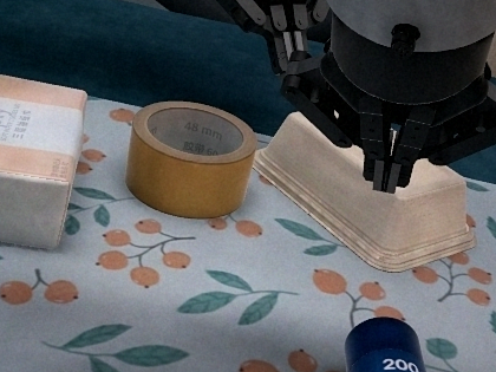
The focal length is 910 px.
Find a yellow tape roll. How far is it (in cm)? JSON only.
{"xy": [184, 138], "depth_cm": 74.9}
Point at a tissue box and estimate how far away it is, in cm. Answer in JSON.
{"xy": [36, 151], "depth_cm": 61.4}
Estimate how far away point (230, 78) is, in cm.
92.4
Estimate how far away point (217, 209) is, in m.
0.692
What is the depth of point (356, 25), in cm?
37.8
